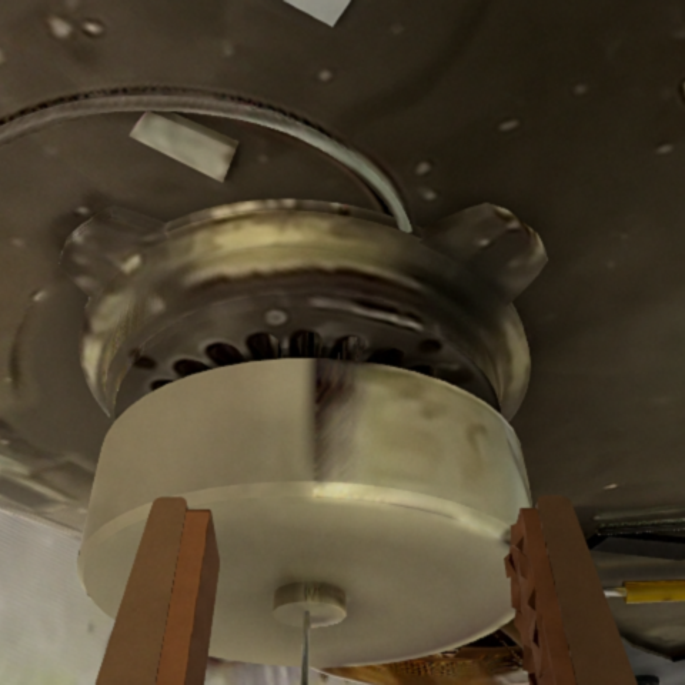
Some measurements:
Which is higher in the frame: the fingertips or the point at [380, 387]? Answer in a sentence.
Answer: In the frame, the point at [380, 387] appears higher than the fingertips.
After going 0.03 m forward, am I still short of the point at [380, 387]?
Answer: Yes.
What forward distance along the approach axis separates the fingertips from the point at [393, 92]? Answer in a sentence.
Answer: Moving straight along its axis, the tool tip reaches the level of the point at [393, 92] after 0.08 m.
